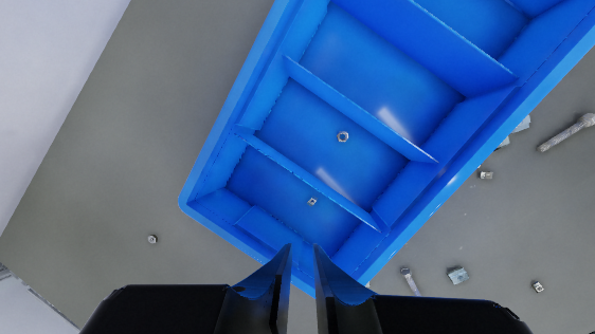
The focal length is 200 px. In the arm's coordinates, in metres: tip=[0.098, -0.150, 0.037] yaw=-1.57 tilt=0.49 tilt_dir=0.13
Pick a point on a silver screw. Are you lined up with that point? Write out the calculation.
Silver screw: pixel (580, 124)
Spot straight below the gripper: (309, 196)
Error right in the image ≈ 0.277 m
Error up in the image ≈ 0.081 m
Image right, in the arm's axes = (cos(yaw), sin(yaw)) = (cos(-1.57), sin(-1.57)) = (0.001, -1.000)
Image up, in the arm's axes = (-sin(yaw), cos(yaw)) = (1.000, 0.001)
Move = error right × image right + error up × image up = 0.277 × (0.001, -1.000) + 0.081 × (1.000, 0.001) = (0.081, -0.277) m
Goal = tip + move = (0.098, -0.150) + (0.081, -0.277) = (0.179, -0.427) m
Distance to move = √(0.081² + (-0.277)²) = 0.289 m
Lined up (within 0.02 m)? 0.289 ≥ 0.02, so no
